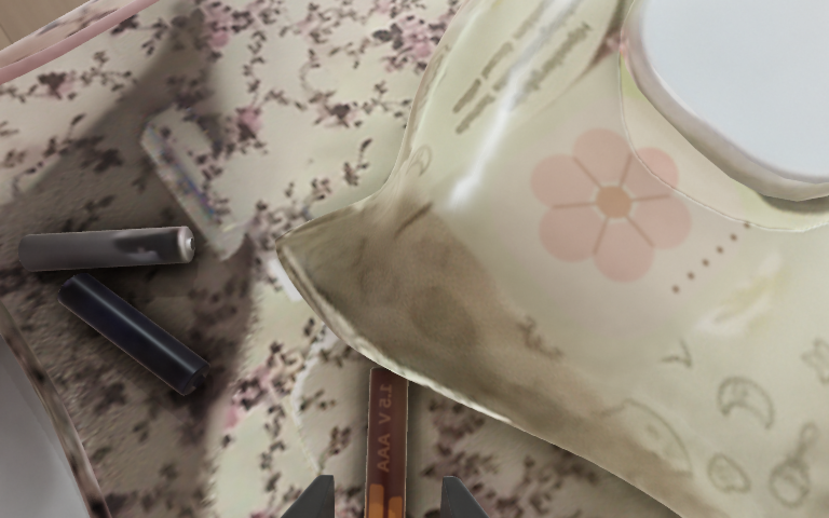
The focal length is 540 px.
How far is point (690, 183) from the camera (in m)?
0.12
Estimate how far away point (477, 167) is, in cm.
10.9
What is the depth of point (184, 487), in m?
0.14
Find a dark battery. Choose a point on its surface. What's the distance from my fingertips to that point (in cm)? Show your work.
Where the fingertips would meet: pixel (388, 501), depth ≈ 10.8 cm
Dark battery: pixel (139, 342), depth ≈ 14.0 cm
Forward = object depth - fingertip depth = 14.0 - 10.8 = 3.2 cm
Right of the fingertips ≈ -6.6 cm
Down from the fingertips ≈ -2.6 cm
Distance = √(forward² + right² + down²) = √(3.2² + (-6.6)² + (-2.6)²) = 7.8 cm
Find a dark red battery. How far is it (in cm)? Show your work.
Position in the image: (378, 469)
Opposite edges: (367, 442), (406, 443)
Size in pixels = √((406 - 367)² + (443 - 442)²) = 39 px
Real size ≈ 1.0 cm
Distance from the camera = focal length × real size / size in pixels = 540 × 1.0 / 39 = 13.8 cm
